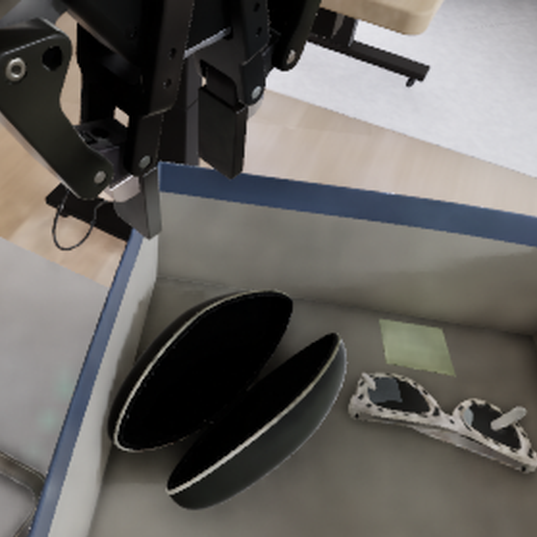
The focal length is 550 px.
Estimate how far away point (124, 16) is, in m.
0.14
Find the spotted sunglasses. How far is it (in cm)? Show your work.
Position in the image: (507, 443)
Edge pixels: (356, 387), (528, 442)
Size in the image = sqrt((528 - 356)**2 + (442 - 387)**2) = 181 px
Actual size ~ 11.6 cm
Depth = focal length * actual size / size in the image = 550 * 11.6 / 181 = 35.2 cm
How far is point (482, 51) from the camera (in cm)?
186.6
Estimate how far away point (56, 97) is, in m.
0.14
